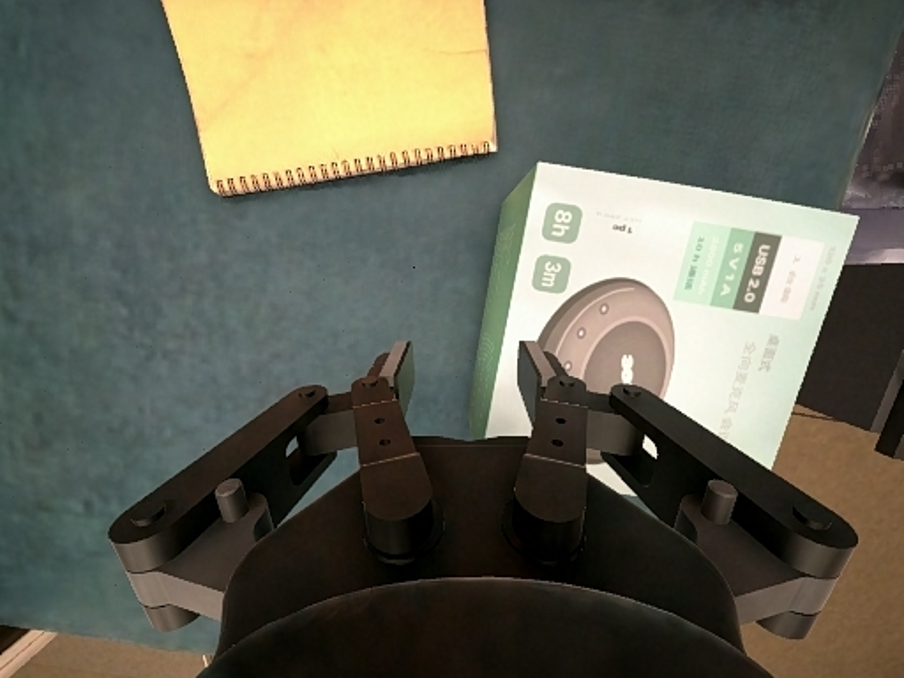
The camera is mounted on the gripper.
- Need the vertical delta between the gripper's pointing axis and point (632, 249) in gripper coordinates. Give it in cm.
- Up: 4.5 cm
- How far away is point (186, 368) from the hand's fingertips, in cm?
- ~25.9 cm
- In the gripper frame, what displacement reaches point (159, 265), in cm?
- Left: 23.5 cm, up: 2.2 cm and forward: 12.9 cm
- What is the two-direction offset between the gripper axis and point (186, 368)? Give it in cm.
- Left: 22.5 cm and down: 5.8 cm
